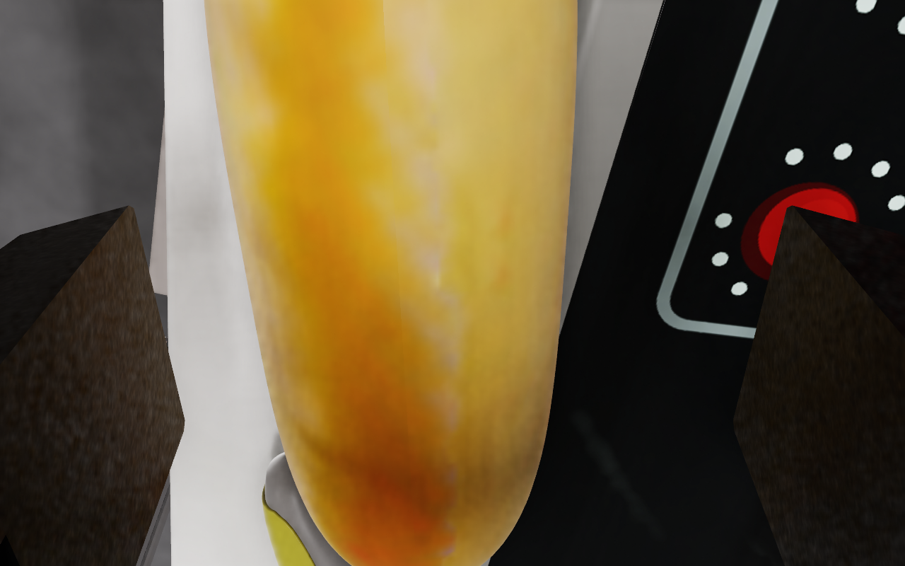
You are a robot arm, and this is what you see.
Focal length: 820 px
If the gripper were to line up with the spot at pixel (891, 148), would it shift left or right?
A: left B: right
B
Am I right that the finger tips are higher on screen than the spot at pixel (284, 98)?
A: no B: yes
A
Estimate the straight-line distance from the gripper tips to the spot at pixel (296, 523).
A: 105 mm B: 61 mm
B
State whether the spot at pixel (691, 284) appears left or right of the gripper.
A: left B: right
B
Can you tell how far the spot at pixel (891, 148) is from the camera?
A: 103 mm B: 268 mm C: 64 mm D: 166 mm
A
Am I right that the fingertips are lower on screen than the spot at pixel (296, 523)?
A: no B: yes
A
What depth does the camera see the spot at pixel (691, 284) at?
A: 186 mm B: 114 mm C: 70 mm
B
